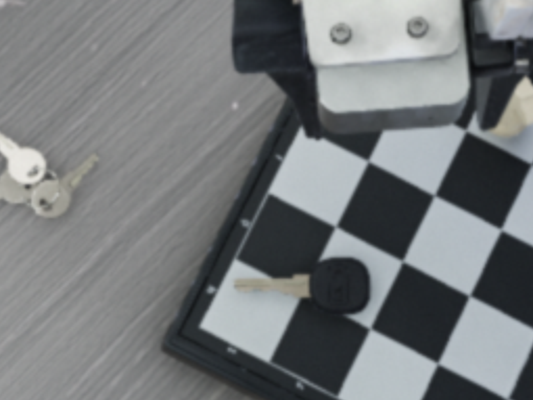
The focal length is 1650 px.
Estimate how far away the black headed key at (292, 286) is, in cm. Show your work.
True span ~ 6.2 cm
Opposite edges: (236, 286), (369, 286)
Span in pixels = 369 - 236 = 133 px
Depth = focal length * true span / span in pixels = 1650 * 6.2 / 133 = 76.9 cm
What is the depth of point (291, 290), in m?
0.765
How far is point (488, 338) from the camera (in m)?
0.771
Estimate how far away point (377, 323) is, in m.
0.769
